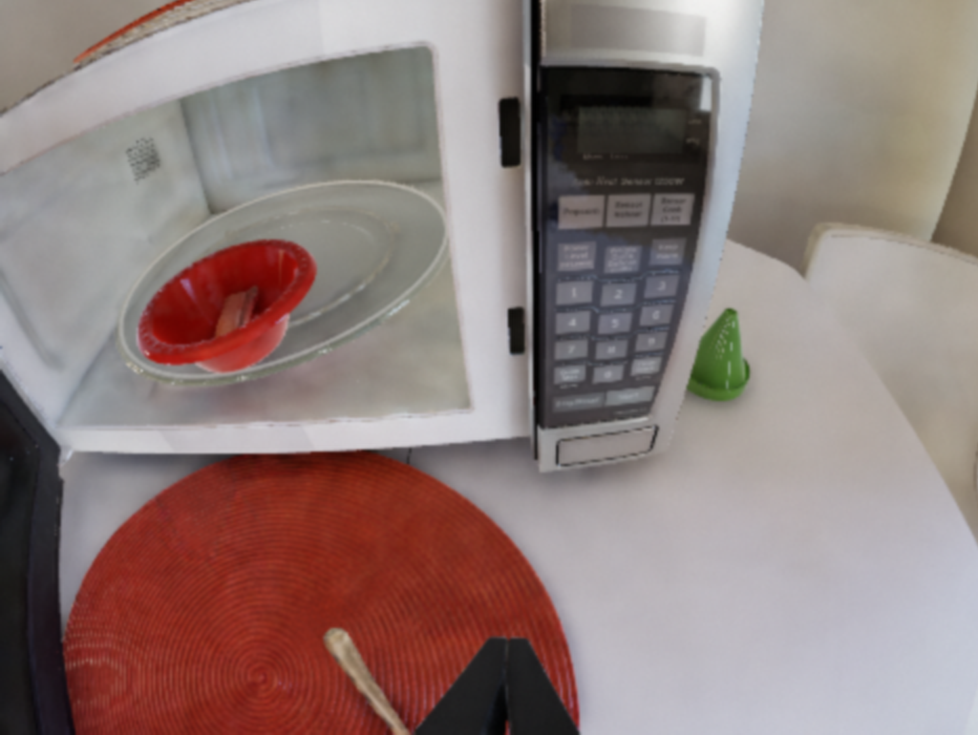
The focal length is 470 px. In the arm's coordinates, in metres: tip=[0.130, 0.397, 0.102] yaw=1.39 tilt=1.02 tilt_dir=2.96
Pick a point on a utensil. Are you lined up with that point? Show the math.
Utensil: at (359, 675)
Where the gripper would land if it went straight down: (523, 712)
Offset right in the picture ≈ -0.092 m
Offset up in the picture ≈ 0.013 m
Picture right, in the arm's axes = (cos(yaw), sin(yaw)) = (cos(1.39), sin(1.39)) = (0.180, 0.984)
Picture up, in the arm's axes = (-sin(yaw), cos(yaw)) = (-0.984, 0.180)
Move = offset right × picture right + offset up × picture up = -0.092 × (0.180, 0.984) + 0.013 × (-0.984, 0.180) = (-0.029, -0.088) m
Goal = tip + move = (0.130, 0.397) + (-0.029, -0.088) = (0.101, 0.309) m
Distance to move = √((-0.029)² + (-0.088)²) = 0.093 m
Lined up (within 0.02 m)? 0.093 ≥ 0.02, so no
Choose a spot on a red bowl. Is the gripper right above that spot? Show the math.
Red bowl: at (194, 337)
Where the gripper would land if it went straight down: (523, 712)
Offset right in the picture ≈ -0.264 m
Offset up in the picture ≈ 0.207 m
Picture right, in the arm's axes = (cos(yaw), sin(yaw)) = (cos(1.39), sin(1.39)) = (0.180, 0.984)
Picture up, in the arm's axes = (-sin(yaw), cos(yaw)) = (-0.984, 0.180)
Move = offset right × picture right + offset up × picture up = -0.264 × (0.180, 0.984) + 0.207 × (-0.984, 0.180) = (-0.251, -0.223) m
Goal = tip + move = (0.130, 0.397) + (-0.251, -0.223) = (-0.121, 0.174) m
Distance to move = √((-0.251)² + (-0.223)²) = 0.336 m
Lined up (within 0.02 m)? 0.336 ≥ 0.02, so no
